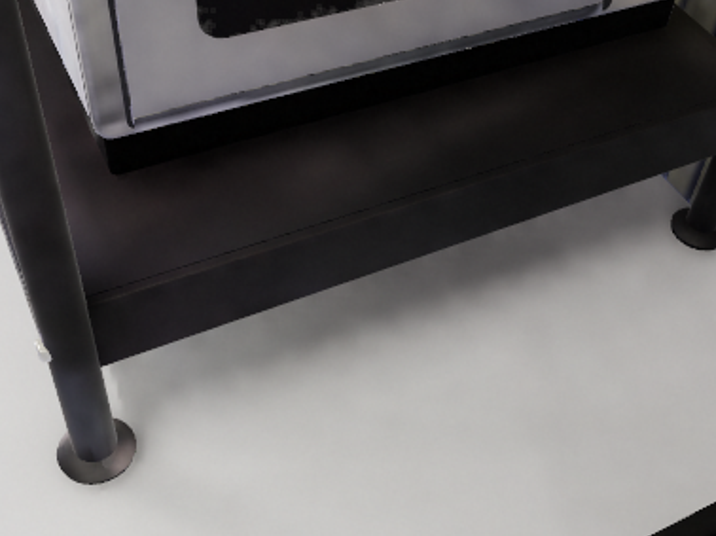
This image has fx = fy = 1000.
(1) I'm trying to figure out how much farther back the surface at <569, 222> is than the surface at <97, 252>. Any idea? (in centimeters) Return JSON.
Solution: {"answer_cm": 17.6}
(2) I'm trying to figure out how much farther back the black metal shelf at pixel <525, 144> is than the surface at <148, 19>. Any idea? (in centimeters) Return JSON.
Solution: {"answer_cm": 9.0}
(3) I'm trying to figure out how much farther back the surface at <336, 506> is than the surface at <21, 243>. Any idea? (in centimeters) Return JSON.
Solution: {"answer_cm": 10.7}
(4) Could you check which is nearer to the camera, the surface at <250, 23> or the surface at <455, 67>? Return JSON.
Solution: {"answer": "surface at <250, 23>"}
